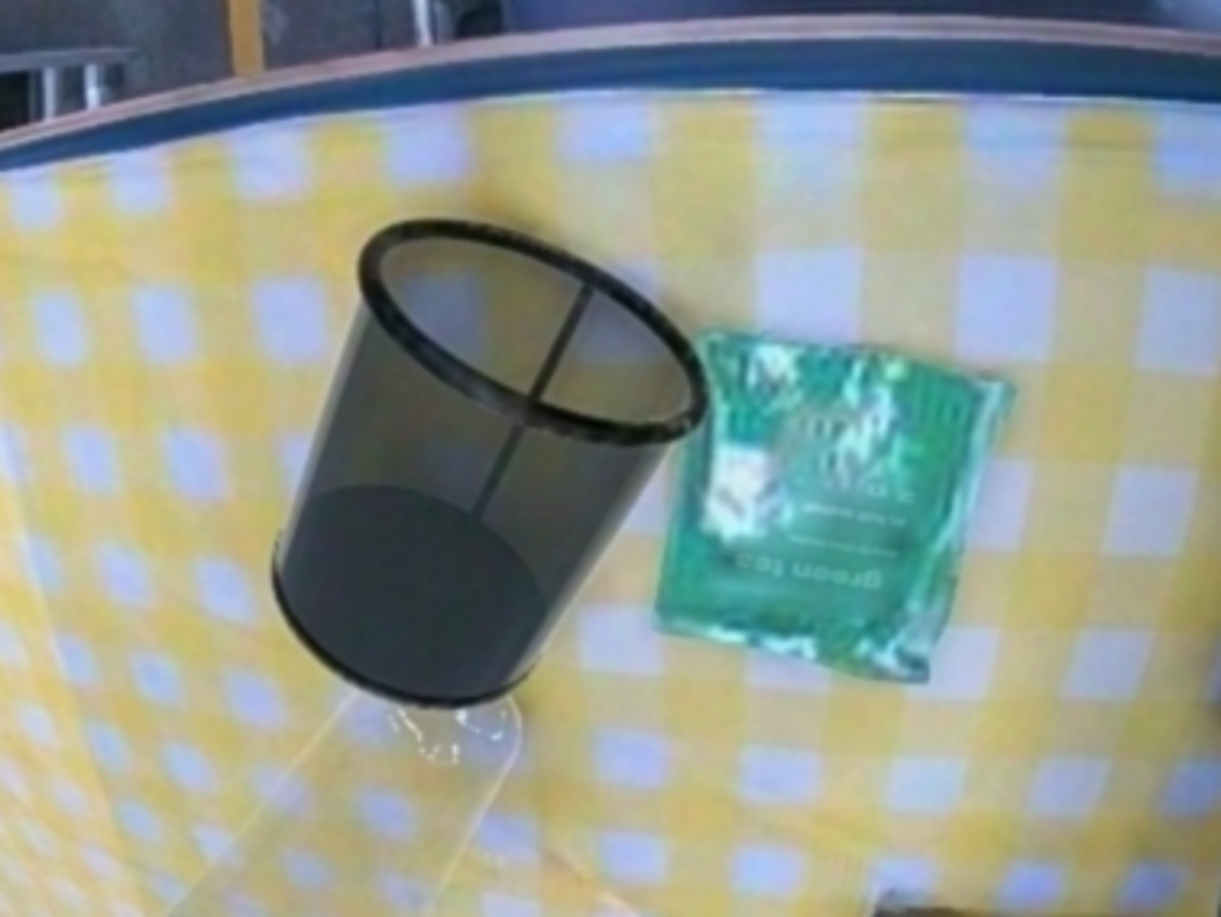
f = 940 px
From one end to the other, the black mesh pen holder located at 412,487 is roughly 12.6 cm.
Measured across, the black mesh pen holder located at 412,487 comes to 7.6 cm.
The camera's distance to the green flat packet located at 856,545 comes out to 25.6 cm.
